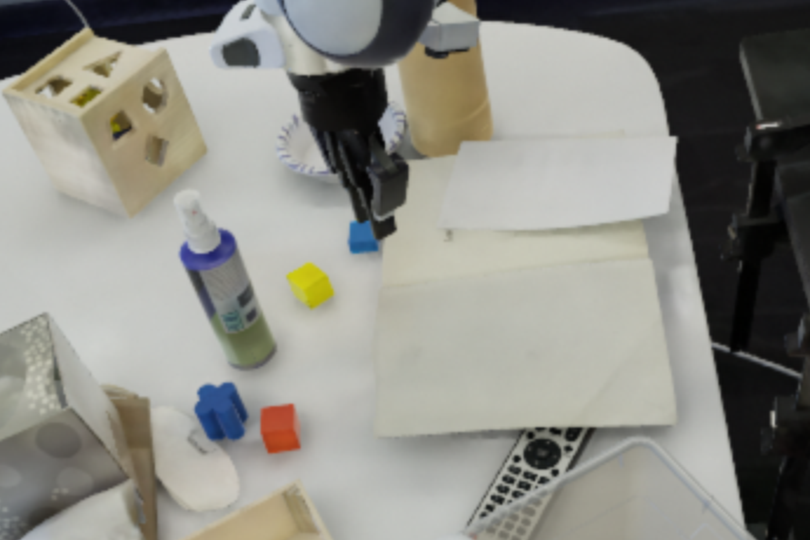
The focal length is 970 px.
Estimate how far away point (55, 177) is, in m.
1.158
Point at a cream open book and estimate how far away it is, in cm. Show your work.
Location: (585, 294)
Endpoints: (378, 298), (657, 287)
Size in pixels = √((657 - 378)² + (298 - 287)²) = 279 px
Actual size ≈ 24.7 cm
Distance from the camera = focal length × actual size / size in pixels = 970 × 24.7 / 279 = 85.9 cm
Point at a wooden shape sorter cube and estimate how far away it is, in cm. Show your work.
Location: (118, 184)
Endpoints: (58, 48), (164, 188)
Size in pixels = √((164 - 58)² + (188 - 48)²) = 176 px
Actual size ≈ 19.9 cm
Distance from the camera = focal length × actual size / size in pixels = 970 × 19.9 / 176 = 109.7 cm
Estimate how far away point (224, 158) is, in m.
1.159
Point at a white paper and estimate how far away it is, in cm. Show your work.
Location: (581, 198)
Endpoints: (448, 187), (670, 181)
Size in pixels = √((670 - 448)² + (187 - 181)²) = 222 px
Actual size ≈ 21.4 cm
Distance from the camera = focal length × actual size / size in pixels = 970 × 21.4 / 222 = 93.5 cm
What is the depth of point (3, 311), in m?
1.052
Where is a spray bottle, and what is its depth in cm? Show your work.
Location: (214, 287)
Endpoints: (202, 307), (253, 284)
Size in pixels = √((253 - 202)² + (307 - 284)²) = 56 px
Actual size ≈ 5.0 cm
Distance from the camera = focal length × actual size / size in pixels = 970 × 5.0 / 56 = 86.6 cm
